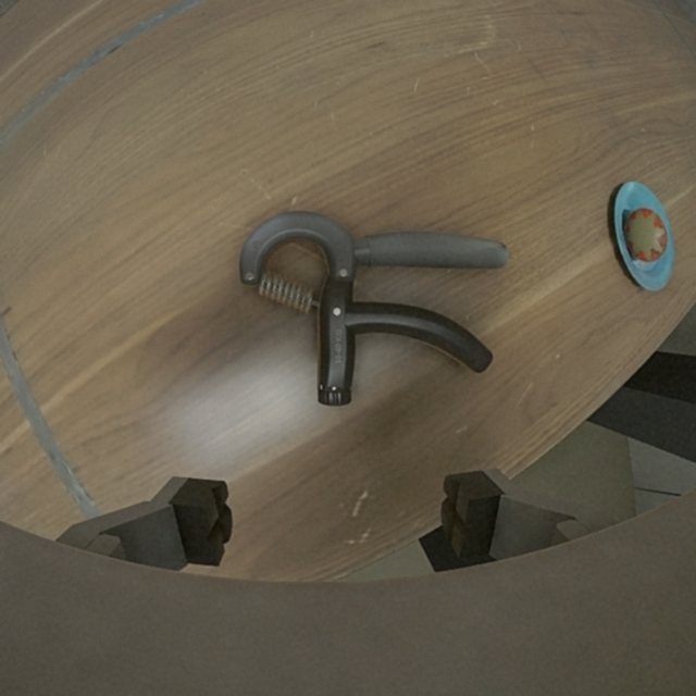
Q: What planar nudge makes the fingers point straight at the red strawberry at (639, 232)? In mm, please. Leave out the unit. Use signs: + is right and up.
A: (240, 122)
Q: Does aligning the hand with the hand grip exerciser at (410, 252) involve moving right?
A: Yes.
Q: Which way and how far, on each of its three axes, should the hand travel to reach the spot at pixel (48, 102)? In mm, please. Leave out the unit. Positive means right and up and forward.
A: (-243, 239, 113)
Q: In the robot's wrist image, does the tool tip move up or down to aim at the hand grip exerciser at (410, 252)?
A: up
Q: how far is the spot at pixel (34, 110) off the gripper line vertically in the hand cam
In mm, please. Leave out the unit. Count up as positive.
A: 237
